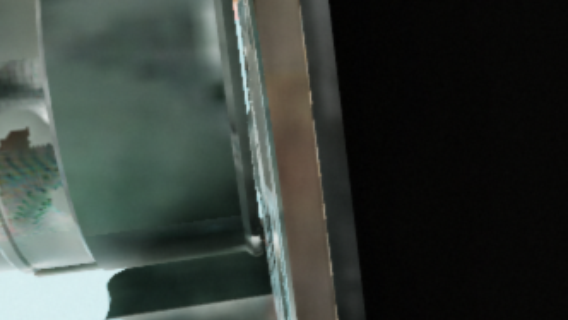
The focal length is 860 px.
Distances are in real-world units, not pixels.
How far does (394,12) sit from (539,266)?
0.205ft

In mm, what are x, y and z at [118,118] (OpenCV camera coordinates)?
(-43, -11, 225)

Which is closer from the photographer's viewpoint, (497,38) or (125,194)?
(497,38)

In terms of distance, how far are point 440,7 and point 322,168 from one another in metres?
0.07

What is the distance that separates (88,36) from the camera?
225 mm

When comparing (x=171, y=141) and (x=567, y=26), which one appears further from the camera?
(x=171, y=141)

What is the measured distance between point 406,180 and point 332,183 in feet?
0.12

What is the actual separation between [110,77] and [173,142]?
2.3cm

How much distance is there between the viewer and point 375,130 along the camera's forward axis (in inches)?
7.14

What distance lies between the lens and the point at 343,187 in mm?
195

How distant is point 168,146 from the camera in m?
0.23

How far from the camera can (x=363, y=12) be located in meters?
0.18

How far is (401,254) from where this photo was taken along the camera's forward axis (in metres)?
0.18

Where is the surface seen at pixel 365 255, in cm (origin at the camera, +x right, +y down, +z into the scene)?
(1.7, 2.0, 18.2)

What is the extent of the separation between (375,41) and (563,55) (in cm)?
4.0

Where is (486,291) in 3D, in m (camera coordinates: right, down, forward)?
(0.044, 0.028, 0.184)

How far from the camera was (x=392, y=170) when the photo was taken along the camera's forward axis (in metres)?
0.18

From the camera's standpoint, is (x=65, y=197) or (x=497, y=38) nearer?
(x=497, y=38)

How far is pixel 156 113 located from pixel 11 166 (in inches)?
1.65

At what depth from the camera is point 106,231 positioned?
0.24m

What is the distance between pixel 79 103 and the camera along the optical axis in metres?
0.22
